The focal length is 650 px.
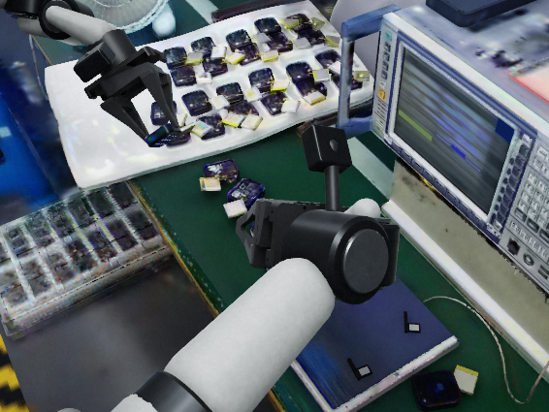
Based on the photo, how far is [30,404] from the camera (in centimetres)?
151.0

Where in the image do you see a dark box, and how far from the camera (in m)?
[462, 11], 0.692 m

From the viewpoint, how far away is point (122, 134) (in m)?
1.014

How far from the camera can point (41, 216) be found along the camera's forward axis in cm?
183.2

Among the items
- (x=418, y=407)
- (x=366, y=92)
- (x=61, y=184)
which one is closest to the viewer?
(x=418, y=407)

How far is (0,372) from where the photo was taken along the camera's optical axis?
156.9cm

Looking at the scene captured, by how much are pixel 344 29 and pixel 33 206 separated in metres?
1.483

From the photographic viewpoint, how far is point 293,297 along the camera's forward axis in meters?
0.429

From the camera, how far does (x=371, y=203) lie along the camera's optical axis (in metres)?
0.525

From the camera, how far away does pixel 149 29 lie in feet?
4.059

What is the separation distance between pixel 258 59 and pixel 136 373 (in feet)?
2.802

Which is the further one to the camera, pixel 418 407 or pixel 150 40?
pixel 150 40

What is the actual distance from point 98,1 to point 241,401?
3.047ft

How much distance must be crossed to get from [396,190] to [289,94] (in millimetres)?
268

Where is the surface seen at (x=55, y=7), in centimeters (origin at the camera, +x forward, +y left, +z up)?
(82.0, 27.6, 25.1)

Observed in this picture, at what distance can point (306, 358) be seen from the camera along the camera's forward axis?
28.85 inches

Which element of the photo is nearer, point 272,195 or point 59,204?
point 272,195

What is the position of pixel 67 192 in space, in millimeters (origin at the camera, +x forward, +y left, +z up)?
(1990, 634, 42)
